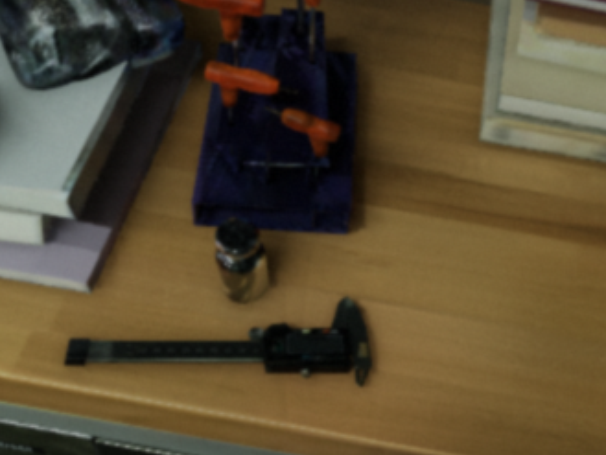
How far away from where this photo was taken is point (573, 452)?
0.628m

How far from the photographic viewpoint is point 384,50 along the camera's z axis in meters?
0.892

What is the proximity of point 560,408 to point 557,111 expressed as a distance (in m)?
0.262

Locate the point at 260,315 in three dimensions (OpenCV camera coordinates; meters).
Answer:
(-0.031, 0.066, 0.697)

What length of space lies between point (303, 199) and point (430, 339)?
0.483ft

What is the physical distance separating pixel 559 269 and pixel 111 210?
354 millimetres

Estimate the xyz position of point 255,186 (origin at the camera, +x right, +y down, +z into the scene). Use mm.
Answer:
(-36, -31, 735)

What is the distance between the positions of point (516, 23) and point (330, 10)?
193mm

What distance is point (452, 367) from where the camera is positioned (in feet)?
2.201

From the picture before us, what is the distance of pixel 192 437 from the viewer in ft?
2.225

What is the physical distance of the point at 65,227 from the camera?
28.63 inches

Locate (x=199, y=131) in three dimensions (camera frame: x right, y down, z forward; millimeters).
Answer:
(-87, -82, 816)

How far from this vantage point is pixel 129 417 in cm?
67.0

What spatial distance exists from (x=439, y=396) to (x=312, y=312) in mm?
116

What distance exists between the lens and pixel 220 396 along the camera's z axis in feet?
2.144

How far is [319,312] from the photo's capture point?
27.55 inches

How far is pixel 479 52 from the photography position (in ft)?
2.936
